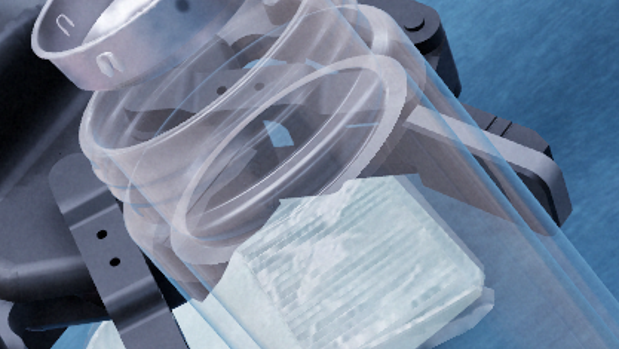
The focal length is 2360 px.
Say how far the silver disc seen at column 137, row 23 is from the spot at pixel column 48, row 40.
Options: 1.4 inches | 0.7 inches
-> 1.4 inches
Going by depth from the camera, is the spot at pixel column 79, row 256 the nearer one relative to the spot at pixel column 186, row 37?
Options: No | Yes
-> No
As seen in the photo, which lies farther from the camera: the spot at pixel column 506, row 128 or the spot at pixel column 48, row 40?
Options: the spot at pixel column 48, row 40 | the spot at pixel column 506, row 128
-> the spot at pixel column 506, row 128
